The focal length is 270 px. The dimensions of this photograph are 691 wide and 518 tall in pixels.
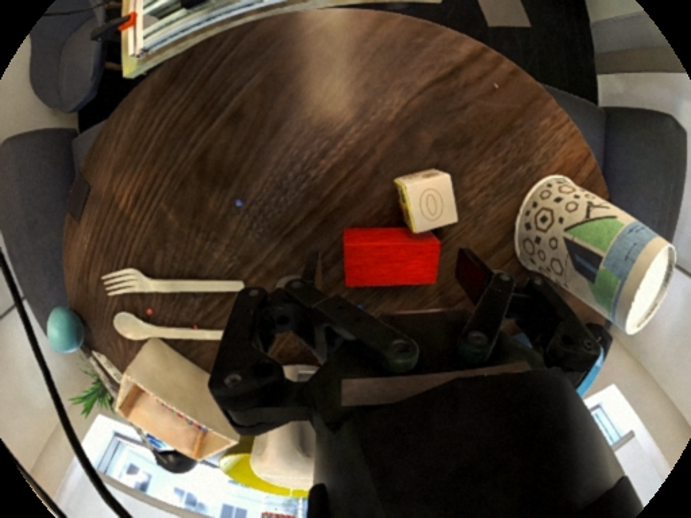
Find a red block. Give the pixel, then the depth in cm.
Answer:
[396,251], 16.0 cm

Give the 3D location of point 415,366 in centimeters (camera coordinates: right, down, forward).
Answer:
(2.1, 3.2, 7.5)

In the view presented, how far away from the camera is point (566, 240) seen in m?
0.132

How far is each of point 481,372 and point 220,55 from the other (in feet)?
0.719

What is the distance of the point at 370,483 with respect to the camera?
0.033 metres

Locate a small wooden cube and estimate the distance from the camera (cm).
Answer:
(433,186), 14.2 cm

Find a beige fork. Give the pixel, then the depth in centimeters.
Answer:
(188, 286), 19.4 centimeters

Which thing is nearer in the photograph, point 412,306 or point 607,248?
point 607,248

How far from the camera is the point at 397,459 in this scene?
34mm

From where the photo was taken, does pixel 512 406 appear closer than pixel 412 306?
Yes

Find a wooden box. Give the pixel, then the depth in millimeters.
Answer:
(169,379), 206 millimeters

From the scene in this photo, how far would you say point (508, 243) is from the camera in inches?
7.50

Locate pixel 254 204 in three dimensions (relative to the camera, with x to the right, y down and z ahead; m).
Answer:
(-0.063, -0.038, 0.176)

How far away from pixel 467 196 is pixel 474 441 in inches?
6.90

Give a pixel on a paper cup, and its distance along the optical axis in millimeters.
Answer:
[612, 238], 99 millimeters

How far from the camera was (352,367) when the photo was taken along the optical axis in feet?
0.252

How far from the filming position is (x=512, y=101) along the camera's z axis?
0.144 m

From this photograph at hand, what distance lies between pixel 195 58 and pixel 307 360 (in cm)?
26.8

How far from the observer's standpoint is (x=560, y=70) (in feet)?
2.852

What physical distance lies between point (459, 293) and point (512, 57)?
4.685 feet

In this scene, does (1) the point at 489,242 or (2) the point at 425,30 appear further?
(1) the point at 489,242

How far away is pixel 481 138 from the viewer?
0.157m

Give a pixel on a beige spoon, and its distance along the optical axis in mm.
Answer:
[122, 320], 214 mm
